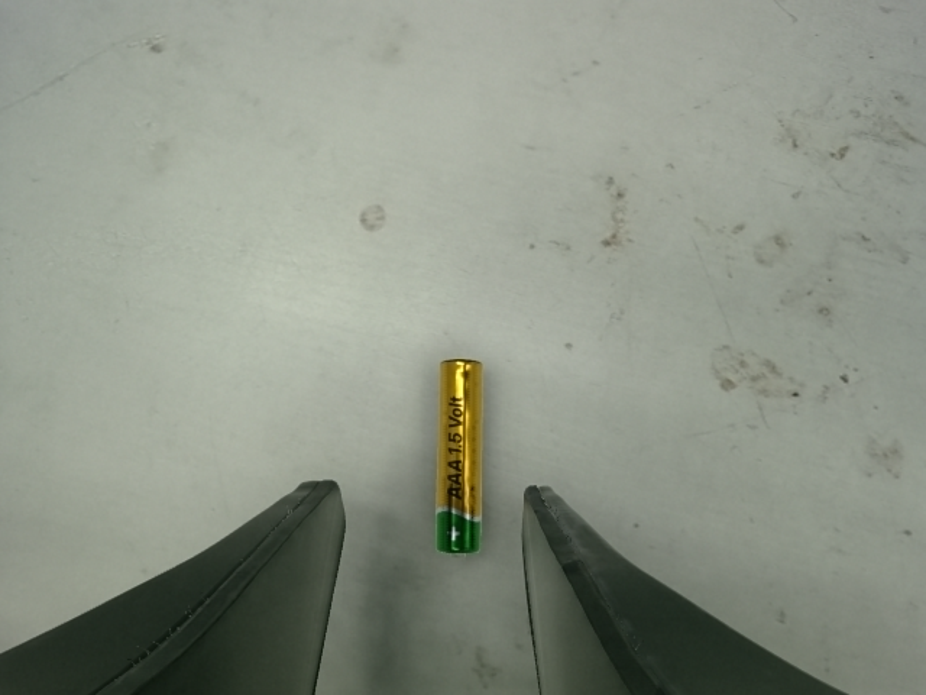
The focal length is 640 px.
Operator: Distance between end-effector fingertips and the spot at column 472, row 404, in cm? Answer in a sentence.
Robot: The gap is 3.2 cm.
Operator: What left-right shift would put the TCP in line with the spot at column 469, row 362, in cm? Tell me briefly.
Robot: Best guess: 0.8 cm right.
Operator: How much further along its pointing direction must the tool tip go to reach the level of the spot at column 469, row 362, in cm? Tell me briefly.
Robot: Close to 3.6 cm.
